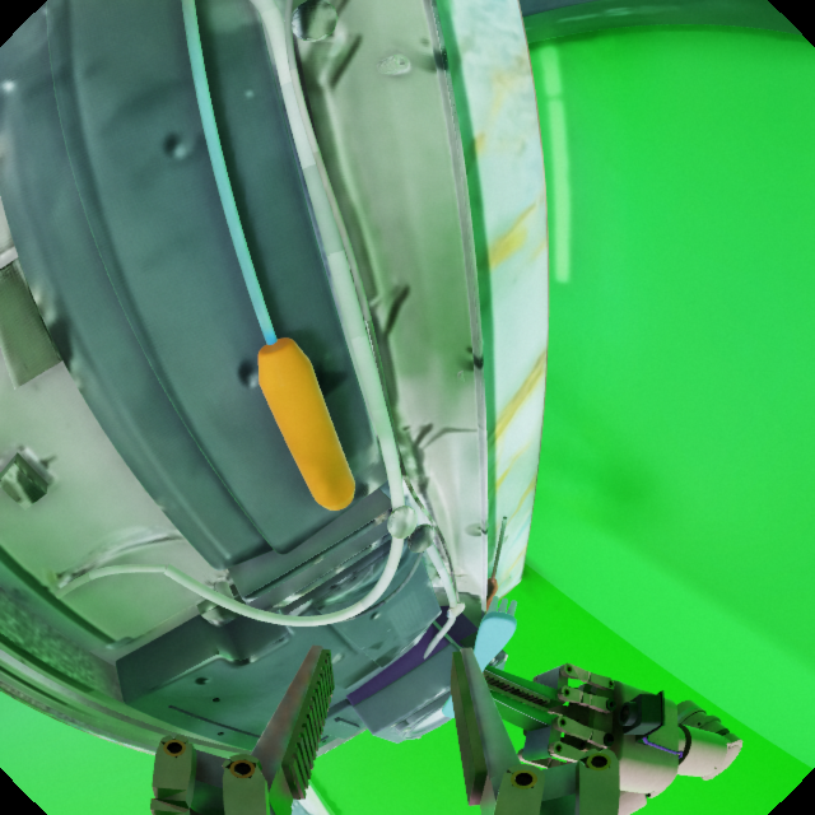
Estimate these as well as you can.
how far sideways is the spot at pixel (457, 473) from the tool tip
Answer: right 1.7 inches
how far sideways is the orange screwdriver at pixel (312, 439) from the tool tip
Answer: left 1.4 inches
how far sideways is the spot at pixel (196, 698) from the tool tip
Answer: left 5.8 inches
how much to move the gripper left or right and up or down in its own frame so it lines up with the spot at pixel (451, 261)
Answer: right 1.1 inches, up 6.7 inches
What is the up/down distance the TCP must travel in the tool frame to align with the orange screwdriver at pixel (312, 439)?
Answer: up 3.3 inches
